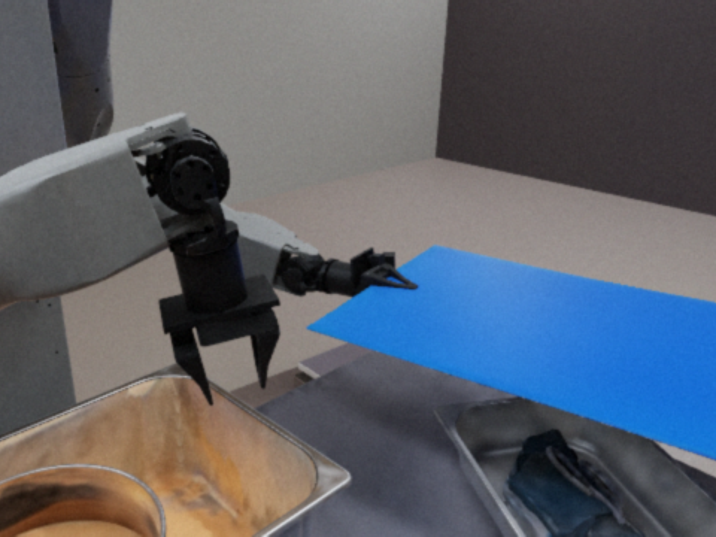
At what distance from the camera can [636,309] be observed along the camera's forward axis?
3.281ft

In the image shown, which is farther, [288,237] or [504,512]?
[288,237]

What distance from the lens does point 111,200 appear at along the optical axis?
47.4cm

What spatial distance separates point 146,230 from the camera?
497 millimetres

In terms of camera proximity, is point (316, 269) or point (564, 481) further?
point (316, 269)

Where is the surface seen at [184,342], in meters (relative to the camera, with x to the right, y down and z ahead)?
(-0.154, 0.066, 0.572)

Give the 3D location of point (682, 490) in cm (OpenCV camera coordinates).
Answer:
(40.3, 27.6, 84.6)

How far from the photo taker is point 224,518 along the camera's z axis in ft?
2.72

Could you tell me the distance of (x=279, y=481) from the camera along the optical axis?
76.6 centimetres

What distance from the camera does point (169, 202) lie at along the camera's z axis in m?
0.51

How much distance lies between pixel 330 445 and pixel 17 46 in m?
0.68

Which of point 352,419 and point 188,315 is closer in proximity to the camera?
point 188,315

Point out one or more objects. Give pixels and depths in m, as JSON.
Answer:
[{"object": "blue board", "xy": [546, 346], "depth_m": 0.878}]

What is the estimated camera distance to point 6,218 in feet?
1.45

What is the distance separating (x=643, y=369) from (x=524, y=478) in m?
0.21

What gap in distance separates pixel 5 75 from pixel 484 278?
758mm

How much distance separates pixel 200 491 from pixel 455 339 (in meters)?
0.40

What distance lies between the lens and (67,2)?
2.837 ft
